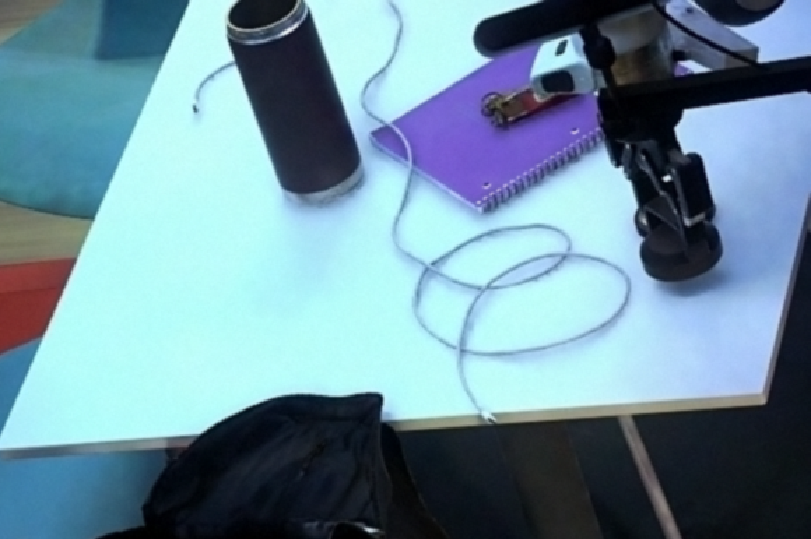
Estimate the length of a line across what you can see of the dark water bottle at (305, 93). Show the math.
Actual span ~ 8.6 cm
Opposite edges: (253, 112), (335, 83)
Span in pixels = sqrt((335 - 253)**2 + (112 - 83)**2) = 87 px
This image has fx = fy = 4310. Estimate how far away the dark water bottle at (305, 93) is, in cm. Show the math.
Depth = focal length * actual span / span in pixels = 4310 * 8.6 / 87 = 426.0 cm
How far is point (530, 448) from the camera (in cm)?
439.2
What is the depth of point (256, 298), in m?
4.175
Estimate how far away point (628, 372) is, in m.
3.909
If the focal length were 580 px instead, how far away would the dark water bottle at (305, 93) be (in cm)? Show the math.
Depth = focal length * actual span / span in pixels = 580 * 8.6 / 87 = 57.3 cm
